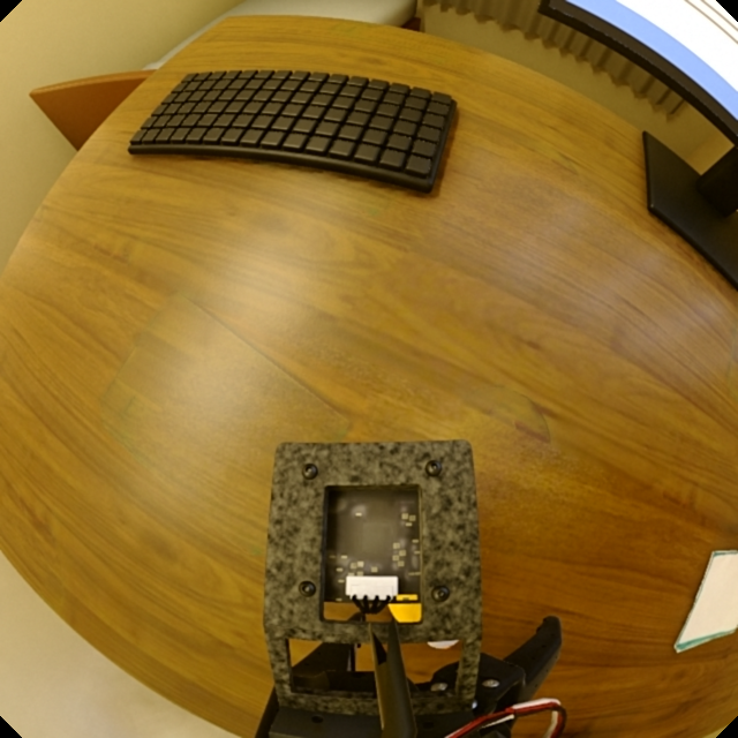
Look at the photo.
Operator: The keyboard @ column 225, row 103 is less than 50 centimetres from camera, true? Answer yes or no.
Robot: yes
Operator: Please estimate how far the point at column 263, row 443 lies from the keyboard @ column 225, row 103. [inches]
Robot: ~11.3 inches
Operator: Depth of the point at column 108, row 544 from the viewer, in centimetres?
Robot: ~18.0 centimetres
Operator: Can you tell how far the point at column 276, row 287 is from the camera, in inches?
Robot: ~8.4 inches
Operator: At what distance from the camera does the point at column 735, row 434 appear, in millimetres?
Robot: ~199 millimetres
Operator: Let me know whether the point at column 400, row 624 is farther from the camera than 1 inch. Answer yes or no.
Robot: yes
